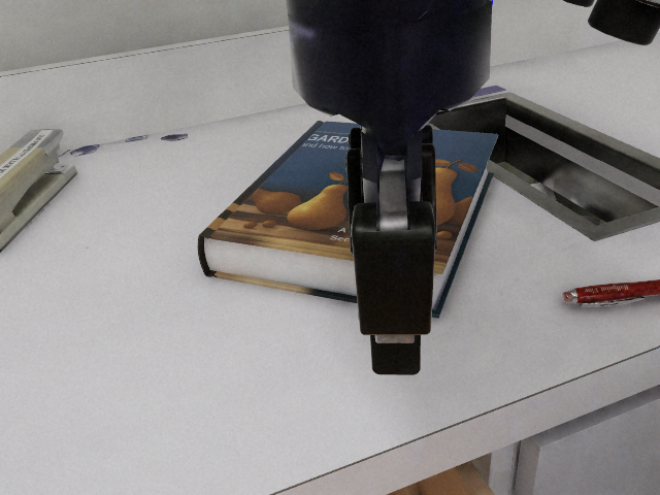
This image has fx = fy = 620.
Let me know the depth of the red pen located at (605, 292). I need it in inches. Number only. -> 17.0
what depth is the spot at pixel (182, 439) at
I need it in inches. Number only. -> 14.2
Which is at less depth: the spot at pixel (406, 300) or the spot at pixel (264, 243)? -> spot at pixel (406, 300)
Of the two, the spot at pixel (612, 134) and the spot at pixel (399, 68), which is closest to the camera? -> spot at pixel (399, 68)
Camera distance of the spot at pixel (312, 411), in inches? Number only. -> 14.6
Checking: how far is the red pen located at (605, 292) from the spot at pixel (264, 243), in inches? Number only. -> 9.7
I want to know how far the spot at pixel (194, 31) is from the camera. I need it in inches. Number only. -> 30.6
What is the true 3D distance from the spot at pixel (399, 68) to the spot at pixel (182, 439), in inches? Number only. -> 10.1
